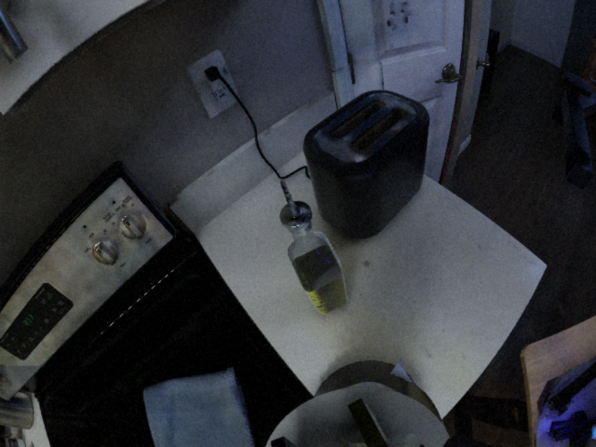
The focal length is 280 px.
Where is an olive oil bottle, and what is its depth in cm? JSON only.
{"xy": [302, 251], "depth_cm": 30.9}
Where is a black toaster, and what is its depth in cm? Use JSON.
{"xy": [354, 168], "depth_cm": 38.1}
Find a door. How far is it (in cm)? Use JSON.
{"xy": [469, 45], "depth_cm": 68.9}
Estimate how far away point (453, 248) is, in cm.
46.9
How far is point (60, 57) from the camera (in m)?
0.092
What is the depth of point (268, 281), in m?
0.523
